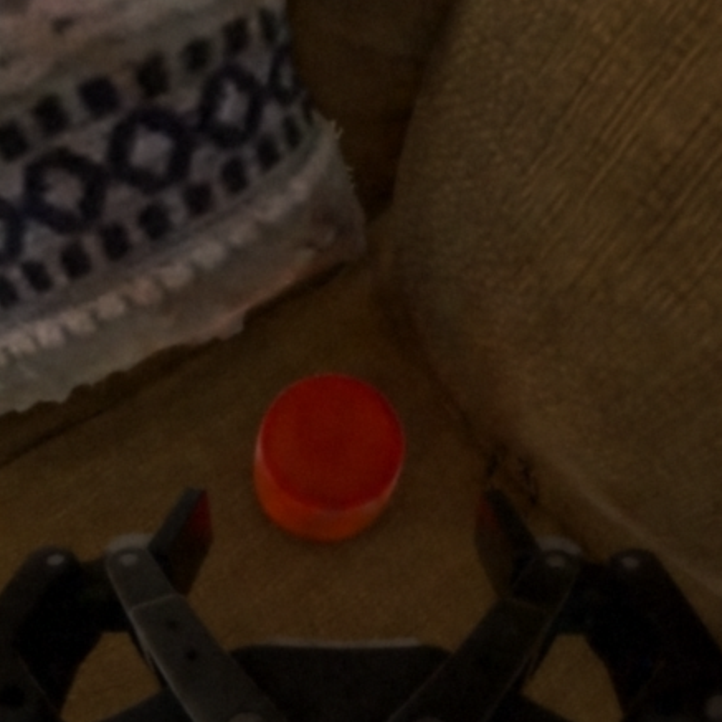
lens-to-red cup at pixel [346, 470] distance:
18.2cm
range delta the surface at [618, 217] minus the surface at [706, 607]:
-9.7cm
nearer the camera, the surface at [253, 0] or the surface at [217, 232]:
the surface at [253, 0]
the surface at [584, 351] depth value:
16.1cm
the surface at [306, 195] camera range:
23.5cm
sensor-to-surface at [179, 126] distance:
17.1cm
